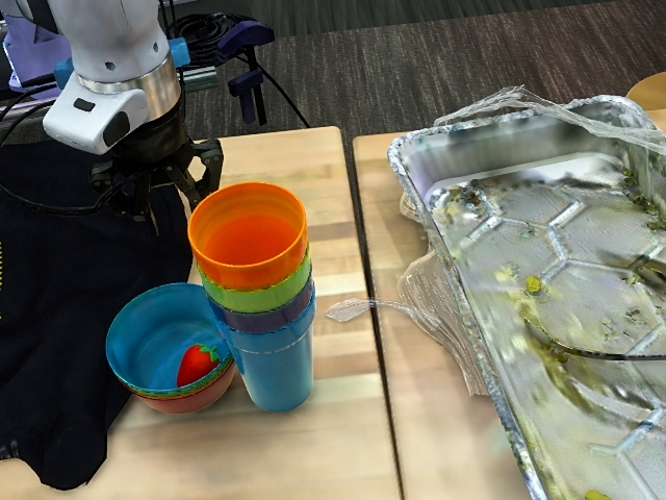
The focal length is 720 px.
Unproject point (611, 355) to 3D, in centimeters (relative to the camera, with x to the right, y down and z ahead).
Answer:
(26.3, 10.0, 68.1)

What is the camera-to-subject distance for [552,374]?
0.697 metres

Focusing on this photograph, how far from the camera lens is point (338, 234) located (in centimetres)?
83.6

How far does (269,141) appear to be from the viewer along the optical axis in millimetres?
955

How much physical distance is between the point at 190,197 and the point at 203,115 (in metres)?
1.923

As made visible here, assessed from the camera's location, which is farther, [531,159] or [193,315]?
[531,159]

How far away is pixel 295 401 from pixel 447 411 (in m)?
0.144

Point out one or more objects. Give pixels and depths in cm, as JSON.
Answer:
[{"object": "bowl", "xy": [221, 383], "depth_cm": 67.0}, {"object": "navy plastic tumbler", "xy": [276, 321], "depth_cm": 55.7}, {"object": "orange plastic tumbler", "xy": [267, 238], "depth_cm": 60.0}, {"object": "green plastic tumbler", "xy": [274, 298], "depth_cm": 53.7}]

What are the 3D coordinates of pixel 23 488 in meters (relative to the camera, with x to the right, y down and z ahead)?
(-0.280, 0.215, 0.651)

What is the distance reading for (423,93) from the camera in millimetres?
2610

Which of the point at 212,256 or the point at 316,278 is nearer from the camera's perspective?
the point at 212,256

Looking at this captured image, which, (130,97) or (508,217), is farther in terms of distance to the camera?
(508,217)

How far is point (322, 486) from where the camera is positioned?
2.088ft

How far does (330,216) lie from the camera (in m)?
0.857

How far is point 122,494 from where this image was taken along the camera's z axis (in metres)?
0.642

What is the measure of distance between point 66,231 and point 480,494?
0.552m

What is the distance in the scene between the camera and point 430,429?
667 mm

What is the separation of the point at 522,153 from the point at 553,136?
0.041 m
